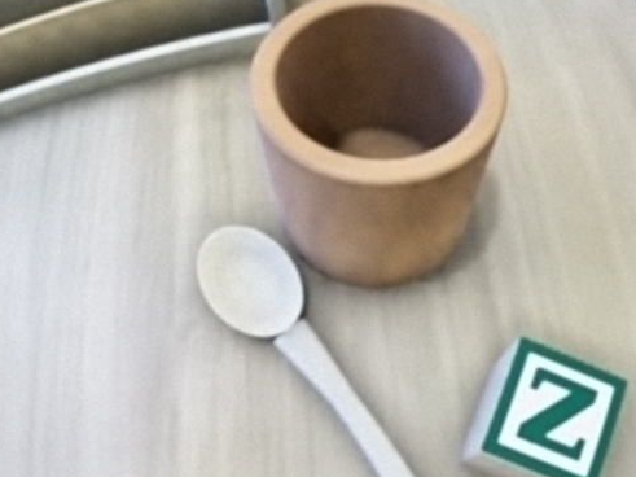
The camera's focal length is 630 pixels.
<question>Give me the range from the camera to the brown cup at (369, 130).
1: 18.9 centimetres
2: 10.4 centimetres
3: 34.3 centimetres
4: 5.7 centimetres</question>
<answer>1: 18.9 centimetres</answer>
<question>Estimate depth: the toy block at (573, 416).
1: 127.5 centimetres
2: 27.4 centimetres
3: 59.1 centimetres
4: 12.7 centimetres</question>
<answer>4: 12.7 centimetres</answer>
<question>Please compute the straight-line distance between the toy block at (573, 416) and the wooden spoon at (253, 285).
1: 9.1 centimetres
2: 12.8 centimetres
3: 4.5 centimetres
4: 6.4 centimetres</question>
<answer>1: 9.1 centimetres</answer>
<question>How far does the wooden spoon at (253, 285) lie from the point of view of this shot?
1: 7.9 centimetres
2: 3.7 centimetres
3: 17.2 centimetres</question>
<answer>3: 17.2 centimetres</answer>
<question>Determine whether pixel (421, 358) or pixel (236, 171) is closer to the camera.
1: pixel (236, 171)
2: pixel (421, 358)</question>
<answer>2: pixel (421, 358)</answer>
<question>Measure the straight-line distance from the brown cup at (369, 130) to pixel (420, 364).
1: 4.1 centimetres
2: 7.2 centimetres</question>
<answer>2: 7.2 centimetres</answer>
